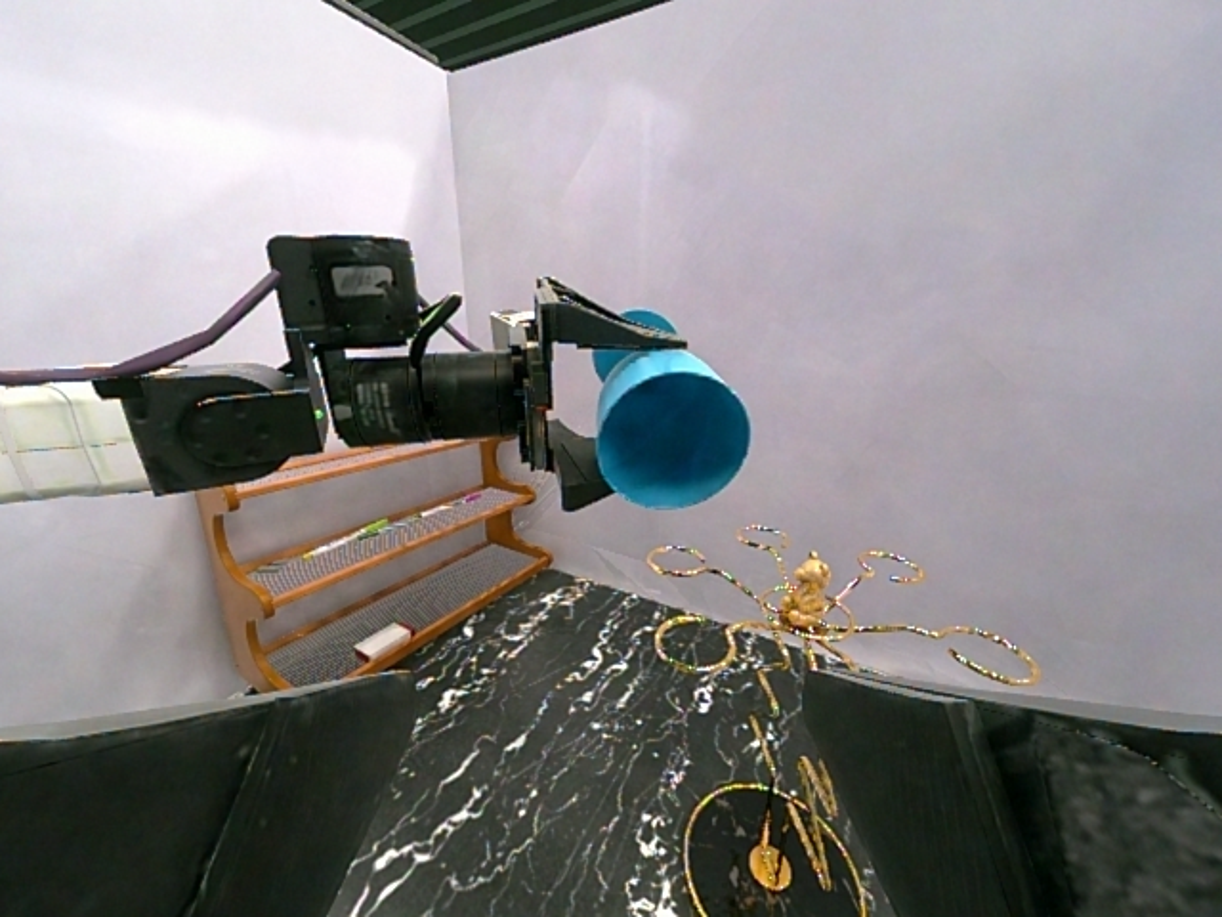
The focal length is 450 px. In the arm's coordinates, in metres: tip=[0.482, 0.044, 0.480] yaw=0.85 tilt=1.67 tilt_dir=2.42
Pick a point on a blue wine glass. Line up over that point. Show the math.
Blue wine glass: at (680, 451)
Where the gripper would land: below the picture
Offset right in the picture ~ 0.046 m
Offset up in the picture ~ 0.211 m
Picture right, in the arm's axes = (cos(yaw), sin(yaw)) = (cos(0.85), sin(0.85)) = (0.660, 0.751)
Picture up, in the arm's axes = (-sin(yaw), cos(yaw)) = (-0.751, 0.660)
Move = offset right * picture right + offset up * picture up = 0.046 * (0.660, 0.751) + 0.211 * (-0.751, 0.660) = (-0.128, 0.174) m
Target = tip + move = (0.482, 0.044) + (-0.128, 0.174) = (0.354, 0.218) m
Length of the move = sqrt((-0.128)**2 + 0.174**2) = 0.216 m
Lined up before moving (within 0.02 m)? 0.216 >= 0.02, so no
